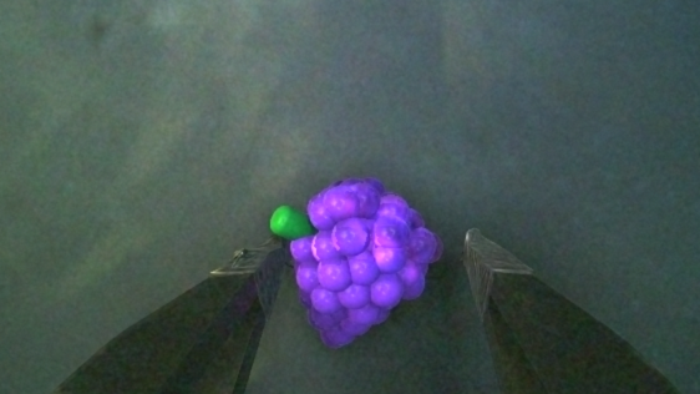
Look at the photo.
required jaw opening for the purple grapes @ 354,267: 4.5 centimetres
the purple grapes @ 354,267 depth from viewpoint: 11.6 centimetres
